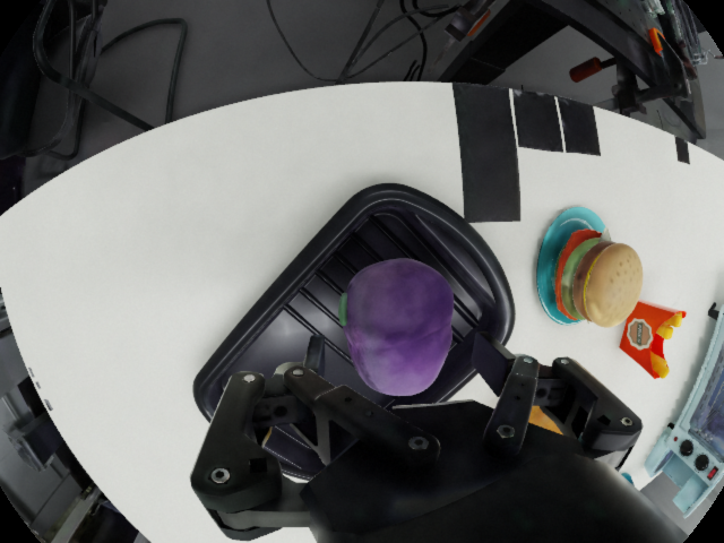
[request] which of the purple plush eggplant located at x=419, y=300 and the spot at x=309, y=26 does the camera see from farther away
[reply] The spot at x=309, y=26 is more distant.
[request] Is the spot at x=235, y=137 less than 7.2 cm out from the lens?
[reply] No
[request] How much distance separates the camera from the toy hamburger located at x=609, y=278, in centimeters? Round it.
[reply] 15 cm from the camera.
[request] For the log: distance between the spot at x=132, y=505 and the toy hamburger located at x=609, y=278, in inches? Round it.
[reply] It comes to 28 in.
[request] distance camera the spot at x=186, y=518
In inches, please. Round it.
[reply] 11 in from the camera.
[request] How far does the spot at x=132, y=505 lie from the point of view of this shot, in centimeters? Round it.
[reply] Looks like 28 cm.
